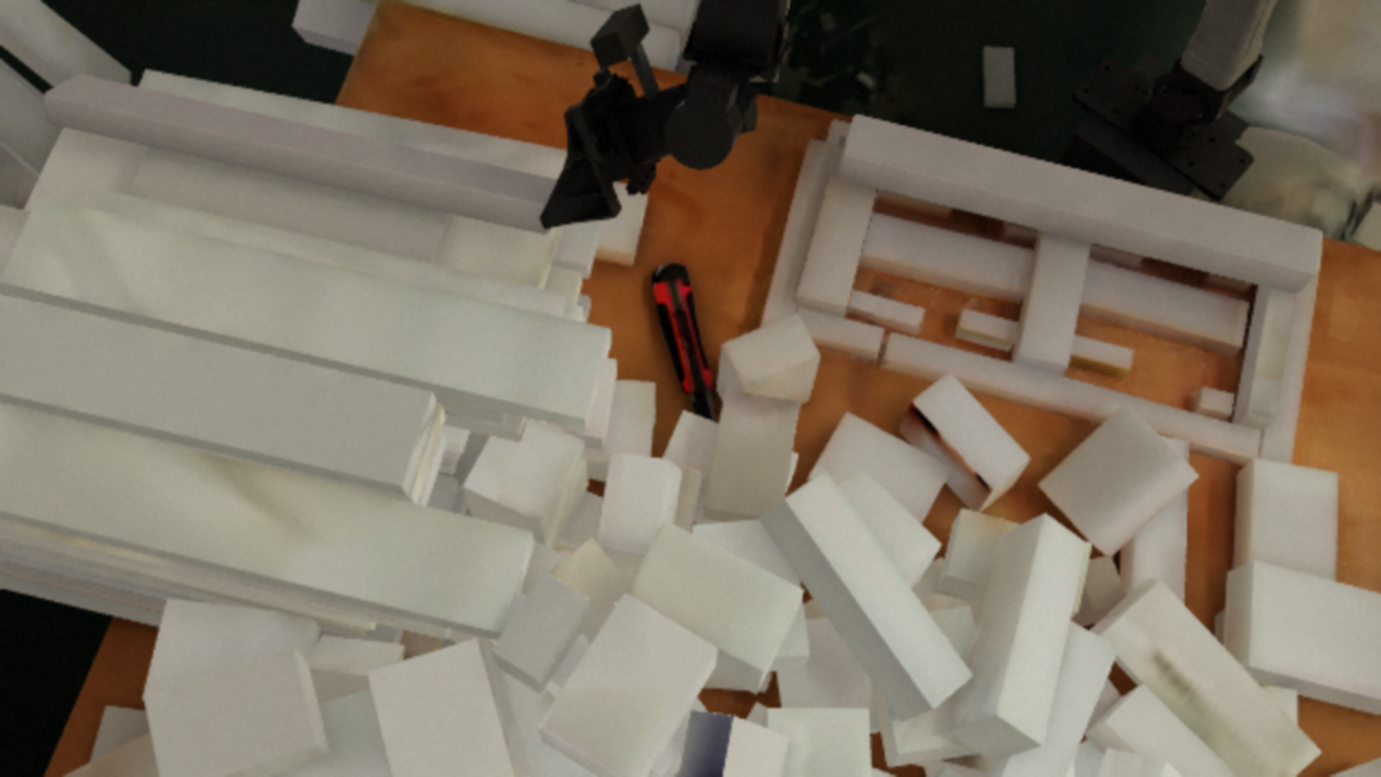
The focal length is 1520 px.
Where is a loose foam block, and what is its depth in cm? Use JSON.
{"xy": [283, 724], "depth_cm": 107.4}
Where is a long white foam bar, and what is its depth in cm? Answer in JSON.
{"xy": [260, 150], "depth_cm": 137.4}
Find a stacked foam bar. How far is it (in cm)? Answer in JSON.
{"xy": [238, 510], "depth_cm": 112.6}
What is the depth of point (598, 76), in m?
1.368
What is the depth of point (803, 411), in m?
1.526
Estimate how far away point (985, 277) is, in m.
1.561
